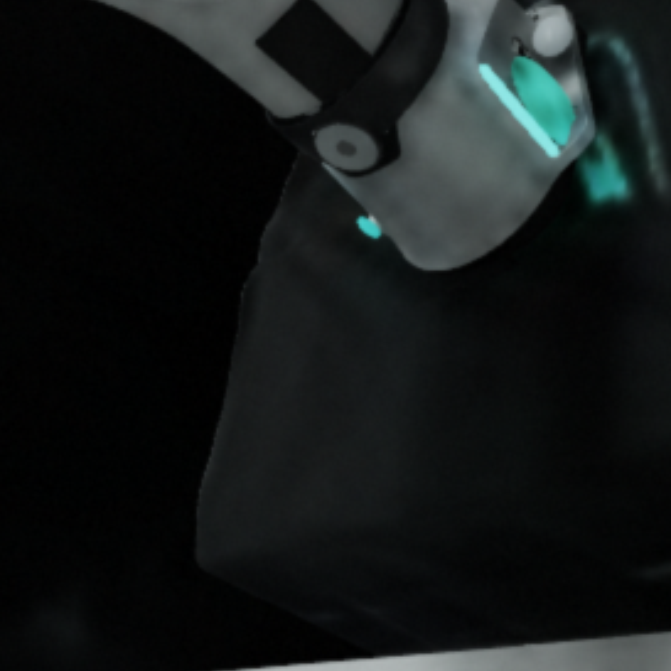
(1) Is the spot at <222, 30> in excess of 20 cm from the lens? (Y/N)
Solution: Y
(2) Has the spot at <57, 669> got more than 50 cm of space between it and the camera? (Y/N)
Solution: Y
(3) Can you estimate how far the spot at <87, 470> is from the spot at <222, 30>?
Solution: 88.8 cm
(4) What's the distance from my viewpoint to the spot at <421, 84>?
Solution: 49.1 cm
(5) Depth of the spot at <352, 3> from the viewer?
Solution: 46.4 cm
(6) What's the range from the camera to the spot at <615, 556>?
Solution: 50.4 cm
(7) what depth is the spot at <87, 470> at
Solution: 125.2 cm
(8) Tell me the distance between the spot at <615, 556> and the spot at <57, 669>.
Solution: 86.3 cm
